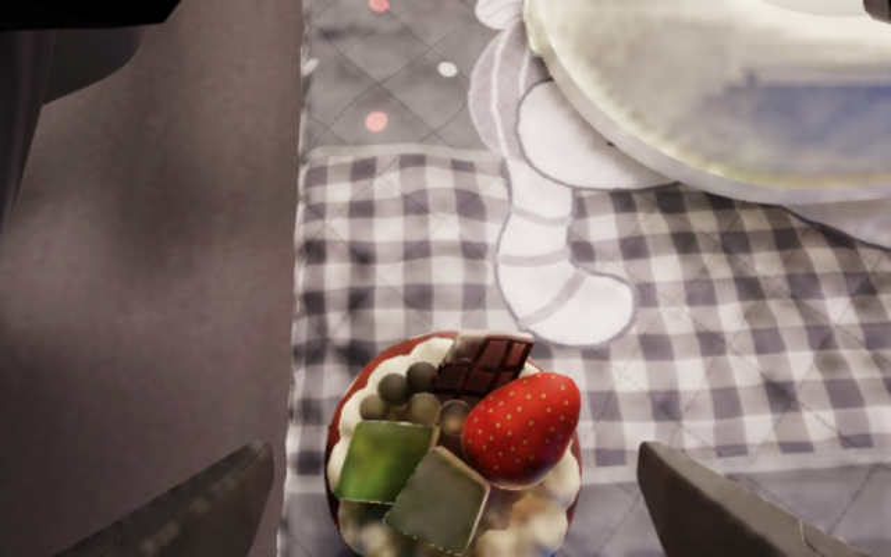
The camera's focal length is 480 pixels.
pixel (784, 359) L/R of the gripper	right
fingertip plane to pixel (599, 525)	29mm
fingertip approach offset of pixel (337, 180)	101mm
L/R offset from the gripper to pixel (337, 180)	left by 46mm
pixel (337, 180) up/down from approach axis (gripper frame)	up by 60mm
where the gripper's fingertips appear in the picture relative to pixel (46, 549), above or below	above
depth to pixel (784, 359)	169mm
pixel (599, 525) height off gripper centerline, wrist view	down by 44mm
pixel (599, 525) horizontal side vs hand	right
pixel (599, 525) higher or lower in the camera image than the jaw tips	lower
